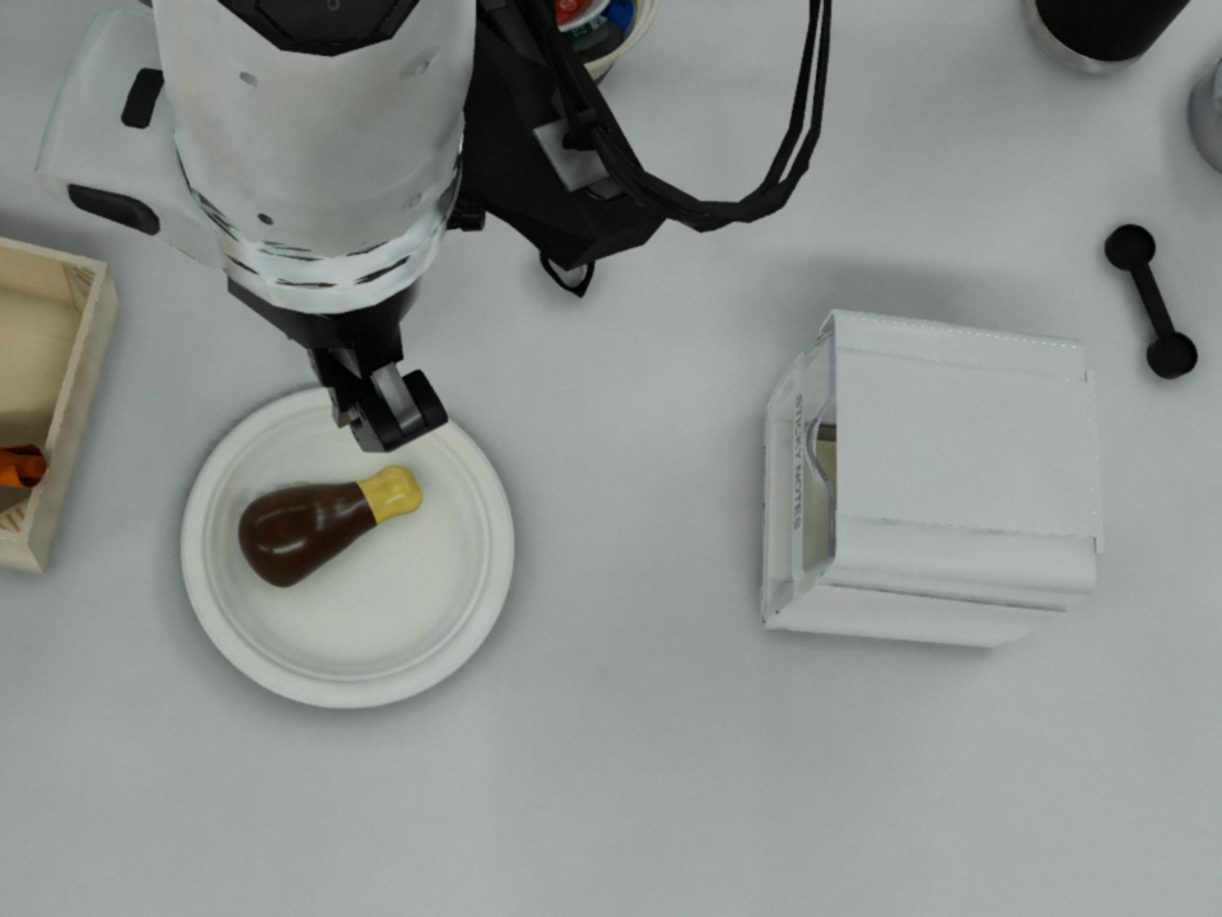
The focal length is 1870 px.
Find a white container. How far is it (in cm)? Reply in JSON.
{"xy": [946, 404], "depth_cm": 79.4}
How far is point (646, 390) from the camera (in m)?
0.92
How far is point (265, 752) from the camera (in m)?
0.84
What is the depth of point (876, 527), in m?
0.77
